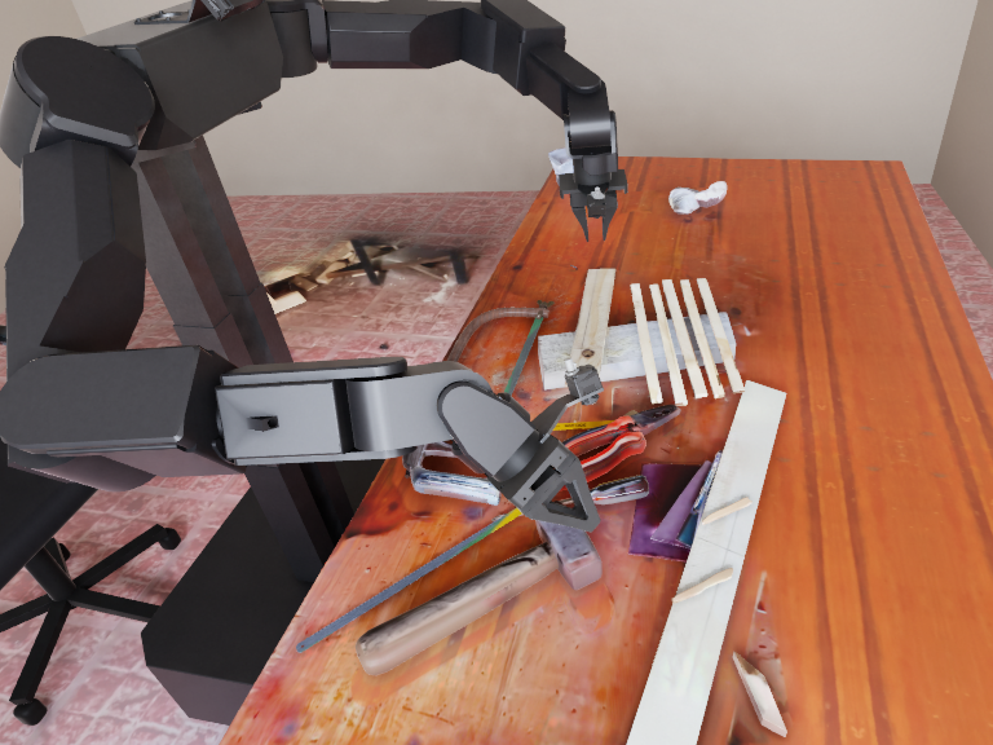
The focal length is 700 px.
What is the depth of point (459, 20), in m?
1.154
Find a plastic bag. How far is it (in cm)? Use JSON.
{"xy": [694, 198], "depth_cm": 143.6}
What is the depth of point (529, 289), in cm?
125.1
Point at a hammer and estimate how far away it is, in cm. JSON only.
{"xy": [455, 607], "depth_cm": 70.3}
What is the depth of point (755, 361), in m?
1.045
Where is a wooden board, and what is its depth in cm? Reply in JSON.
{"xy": [594, 336], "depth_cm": 104.7}
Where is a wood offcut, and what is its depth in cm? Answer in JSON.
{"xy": [766, 718], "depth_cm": 61.7}
